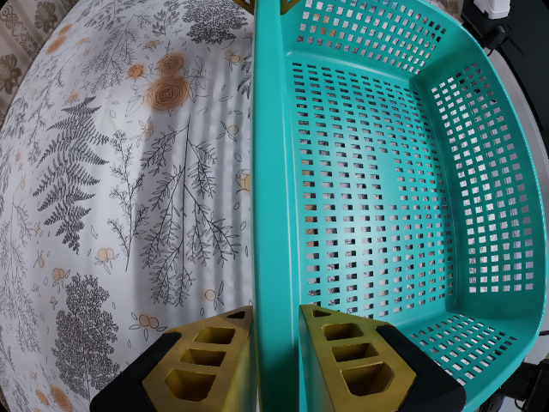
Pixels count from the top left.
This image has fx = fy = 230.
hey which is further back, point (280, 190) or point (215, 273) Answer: point (215, 273)
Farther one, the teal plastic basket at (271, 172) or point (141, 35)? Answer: point (141, 35)
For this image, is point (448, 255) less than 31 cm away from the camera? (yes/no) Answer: yes
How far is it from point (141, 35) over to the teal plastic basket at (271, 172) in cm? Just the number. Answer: 28.2
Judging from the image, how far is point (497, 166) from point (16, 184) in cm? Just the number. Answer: 50.2
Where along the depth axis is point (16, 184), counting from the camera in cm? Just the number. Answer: 13.6
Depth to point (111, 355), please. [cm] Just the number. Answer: 12.9
